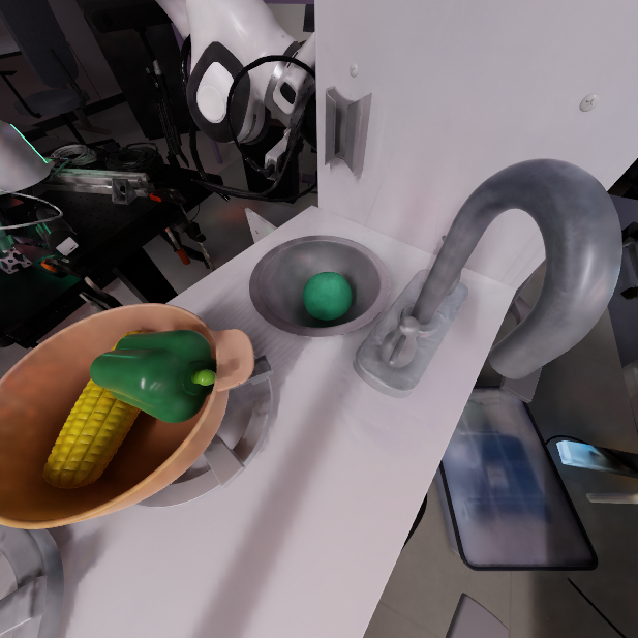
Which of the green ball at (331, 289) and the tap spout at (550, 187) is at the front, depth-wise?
the tap spout
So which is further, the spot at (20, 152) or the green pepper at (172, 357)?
the spot at (20, 152)
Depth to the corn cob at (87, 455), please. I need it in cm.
approximately 12.7 cm
